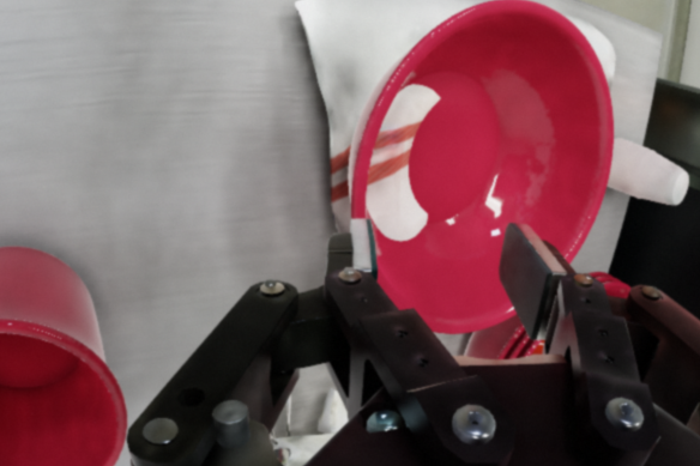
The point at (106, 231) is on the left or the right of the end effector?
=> left
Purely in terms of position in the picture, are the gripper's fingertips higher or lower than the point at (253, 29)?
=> lower
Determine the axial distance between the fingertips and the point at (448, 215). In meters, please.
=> 0.123 m
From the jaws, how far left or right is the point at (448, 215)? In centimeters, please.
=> right by 3.2 cm
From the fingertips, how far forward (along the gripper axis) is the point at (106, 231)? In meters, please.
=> 0.050 m
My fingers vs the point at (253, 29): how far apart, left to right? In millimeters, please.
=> left by 71 mm
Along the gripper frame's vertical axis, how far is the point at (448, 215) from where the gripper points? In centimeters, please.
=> down by 4.0 cm
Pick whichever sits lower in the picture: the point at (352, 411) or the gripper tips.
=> the point at (352, 411)
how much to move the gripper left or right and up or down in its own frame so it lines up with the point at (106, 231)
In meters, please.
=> left by 0.140 m / down by 0.017 m
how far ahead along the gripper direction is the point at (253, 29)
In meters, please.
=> 0.086 m
